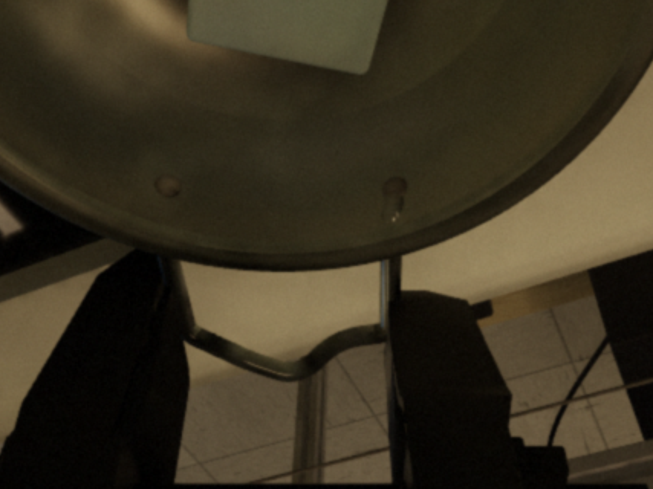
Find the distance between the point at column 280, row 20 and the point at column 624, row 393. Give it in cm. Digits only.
126.6
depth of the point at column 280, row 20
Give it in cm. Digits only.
10.4
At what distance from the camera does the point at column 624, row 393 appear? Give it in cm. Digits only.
126.3
